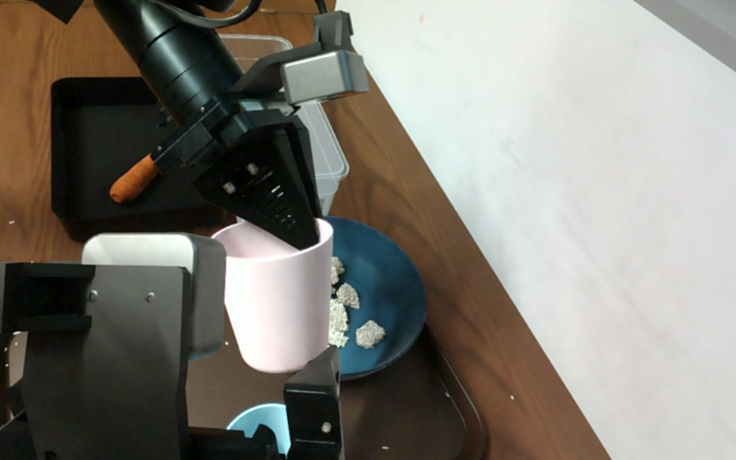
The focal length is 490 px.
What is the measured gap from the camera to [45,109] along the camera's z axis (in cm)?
67.9

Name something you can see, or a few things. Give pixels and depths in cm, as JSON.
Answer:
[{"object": "orange carrot", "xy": [131, 188], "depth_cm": 58.1}]

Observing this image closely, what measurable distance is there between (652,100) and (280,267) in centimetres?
35.7

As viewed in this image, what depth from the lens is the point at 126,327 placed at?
151 millimetres

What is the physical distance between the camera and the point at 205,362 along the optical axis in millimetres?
481

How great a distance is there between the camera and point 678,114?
40.7 cm

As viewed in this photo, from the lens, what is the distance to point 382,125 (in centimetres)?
83.3

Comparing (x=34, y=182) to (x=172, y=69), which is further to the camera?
(x=34, y=182)

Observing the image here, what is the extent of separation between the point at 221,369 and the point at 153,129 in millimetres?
383

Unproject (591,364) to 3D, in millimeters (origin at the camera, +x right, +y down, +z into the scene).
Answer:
(236, 142, 523)

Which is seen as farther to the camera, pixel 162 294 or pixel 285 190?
pixel 285 190

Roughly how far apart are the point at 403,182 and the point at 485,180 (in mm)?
135

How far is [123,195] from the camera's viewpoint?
575mm

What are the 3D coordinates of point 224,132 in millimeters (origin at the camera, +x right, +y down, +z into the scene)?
(-81, -55, 280)

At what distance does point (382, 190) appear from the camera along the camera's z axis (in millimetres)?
720

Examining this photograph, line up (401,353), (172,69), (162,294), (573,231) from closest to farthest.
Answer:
1. (162,294)
2. (172,69)
3. (401,353)
4. (573,231)

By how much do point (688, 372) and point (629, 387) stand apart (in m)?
0.07

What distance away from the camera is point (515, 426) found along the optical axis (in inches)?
20.18
